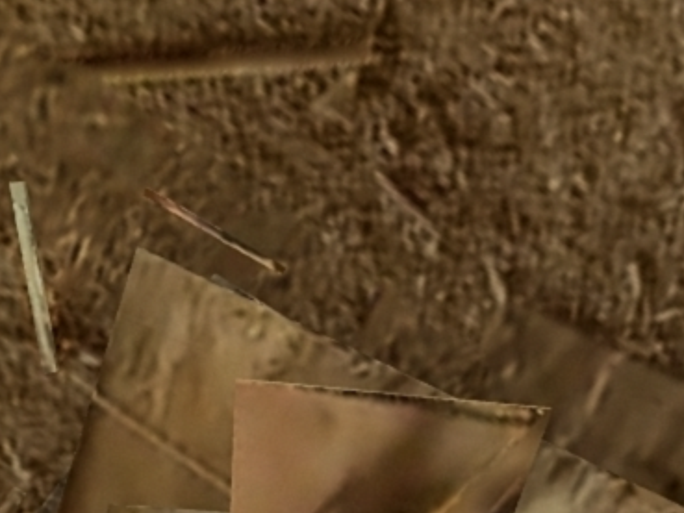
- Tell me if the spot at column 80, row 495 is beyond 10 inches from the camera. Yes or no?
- No
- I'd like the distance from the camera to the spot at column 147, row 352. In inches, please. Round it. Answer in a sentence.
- Its depth is about 7 inches.
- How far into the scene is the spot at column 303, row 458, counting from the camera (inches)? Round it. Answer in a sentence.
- It's roughly 7 inches from the lens.
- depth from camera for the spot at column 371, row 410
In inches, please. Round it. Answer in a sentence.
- The depth is 7 inches.
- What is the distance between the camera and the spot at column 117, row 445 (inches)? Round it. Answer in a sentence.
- I'd say 7 inches.
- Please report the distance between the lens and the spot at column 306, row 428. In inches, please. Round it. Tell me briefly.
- Roughly 7 inches from the viewpoint.
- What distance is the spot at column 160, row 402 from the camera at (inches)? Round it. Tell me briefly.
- Roughly 7 inches from the viewpoint.
